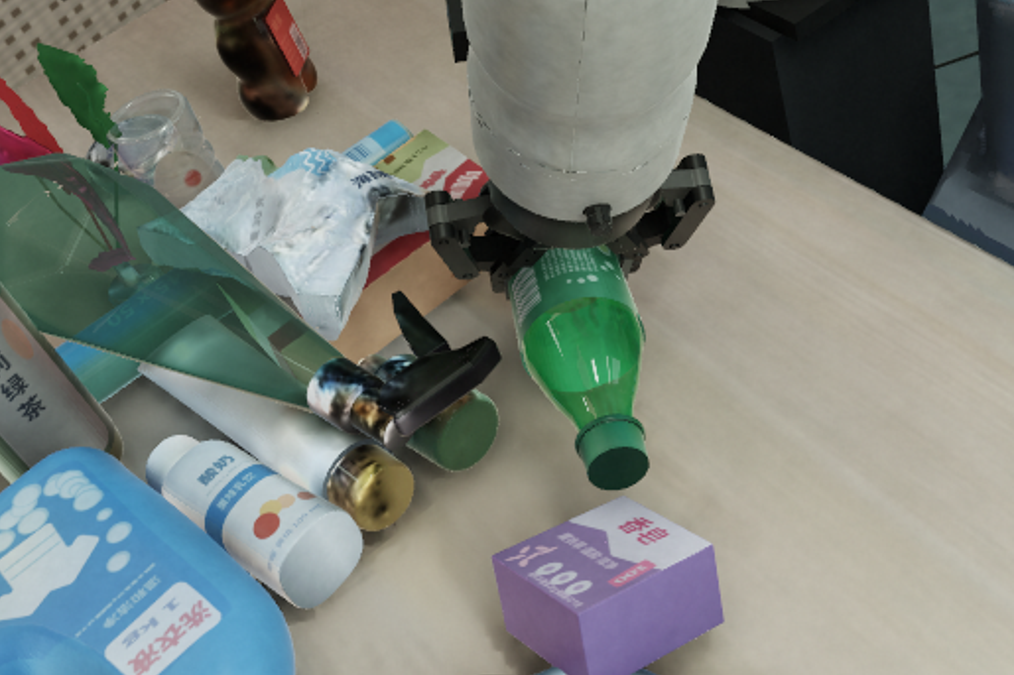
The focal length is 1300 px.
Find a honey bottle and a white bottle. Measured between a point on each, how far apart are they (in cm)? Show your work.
Honey bottle: pixel (274, 69), depth ≈ 92.9 cm
White bottle: pixel (243, 498), depth ≈ 63.3 cm
Difference across the image ≈ 26.7 cm
Depth difference = 92.9 - 63.3 = 29.6 cm
Total distance = √(difference across the image² + depth difference²) = √(26.7² + 29.6²) = 39.9 cm
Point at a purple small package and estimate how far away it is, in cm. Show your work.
Pixel: (654, 601)
Opposite edges: (515, 637), (712, 546)
Size in the image = √((712 - 515)² + (637 - 546)²) = 217 px
Physical size ≈ 9.5 cm
Distance from the camera = focal length × physical size / size in the image = 1300 × 9.5 / 217 = 56.9 cm
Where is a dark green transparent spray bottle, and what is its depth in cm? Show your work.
Pixel: (103, 268)
Opposite edges: (110, 353), (194, 224)
Size in the image = √((194 - 110)² + (353 - 224)²) = 154 px
Physical size ≈ 8.4 cm
Distance from the camera = focal length × physical size / size in the image = 1300 × 8.4 / 154 = 70.9 cm
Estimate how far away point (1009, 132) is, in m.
0.881
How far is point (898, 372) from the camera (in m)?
0.639
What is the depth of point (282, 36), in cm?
91.9
